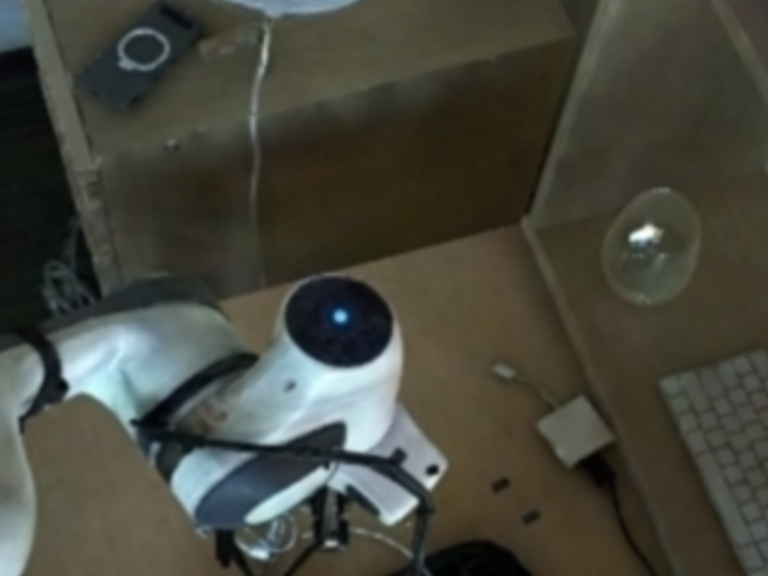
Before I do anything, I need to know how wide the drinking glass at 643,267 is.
0.09 m

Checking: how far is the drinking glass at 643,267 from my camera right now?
1.26 m

